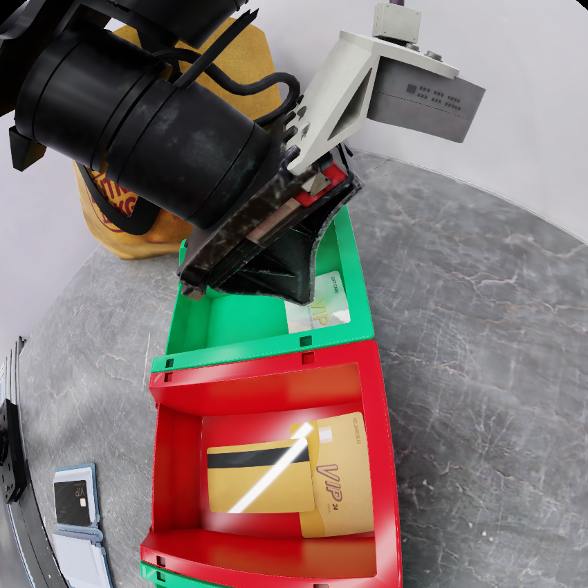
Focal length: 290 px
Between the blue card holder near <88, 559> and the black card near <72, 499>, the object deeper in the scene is the black card.
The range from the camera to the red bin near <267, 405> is 19.1 cm.
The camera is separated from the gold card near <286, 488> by 16.8 cm.
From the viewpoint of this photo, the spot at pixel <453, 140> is 8.2 cm away.
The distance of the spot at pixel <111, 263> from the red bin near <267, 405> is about 41.0 cm.
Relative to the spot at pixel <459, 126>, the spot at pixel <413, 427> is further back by 9.4 cm.
